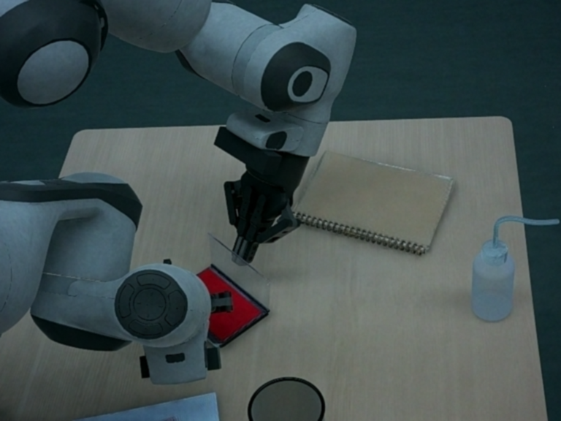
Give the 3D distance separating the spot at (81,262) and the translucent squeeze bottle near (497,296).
The real-world distance between the spot at (81,262) and the translucent squeeze bottle near (497,296) is approximately 2 feet.

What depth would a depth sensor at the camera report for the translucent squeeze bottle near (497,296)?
The image puts the translucent squeeze bottle near (497,296) at a depth of 4 feet.

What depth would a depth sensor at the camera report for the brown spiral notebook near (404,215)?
In camera coordinates, the brown spiral notebook near (404,215) has a depth of 5 feet.

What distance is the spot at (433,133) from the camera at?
Relative to the camera, the spot at (433,133) sits at a depth of 5 feet.

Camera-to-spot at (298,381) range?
The scene depth at the spot at (298,381) is 4 feet.

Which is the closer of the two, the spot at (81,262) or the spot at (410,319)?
Looking at the spot at (81,262) and the spot at (410,319), what sits nearer the lens is the spot at (81,262).

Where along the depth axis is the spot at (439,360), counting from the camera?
The camera sees the spot at (439,360) at a depth of 4 feet.

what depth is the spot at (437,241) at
The spot at (437,241) appears at a camera distance of 5 feet.

